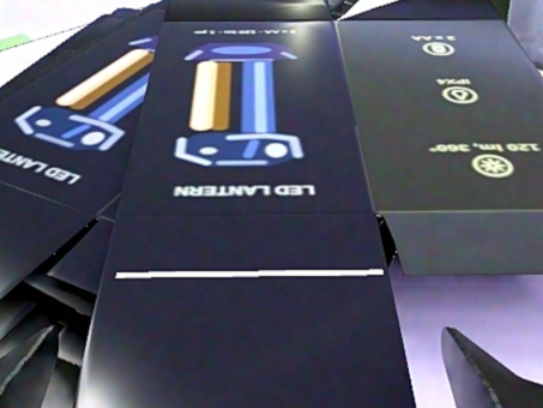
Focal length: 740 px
[INFO] lens-to-surface at <303, 111> distance: 10.3 inches
[INFO] Euclidean the surface at <287, 271>–the black carton seen at <283, 399>: 1.6 inches
[INFO] viewer distance to the black carton seen at <283, 399>: 6.5 inches
[INFO] farther from viewpoint the surface at <498, 169> vs the surface at <287, 271>: the surface at <498, 169>
[INFO] the surface at <64, 211> compared to the surface at <144, 347>, nearer: the surface at <144, 347>
[INFO] the surface at <158, 295> distance from lens: 7.4 inches
[INFO] the surface at <384, 211> camera depth: 8.5 inches
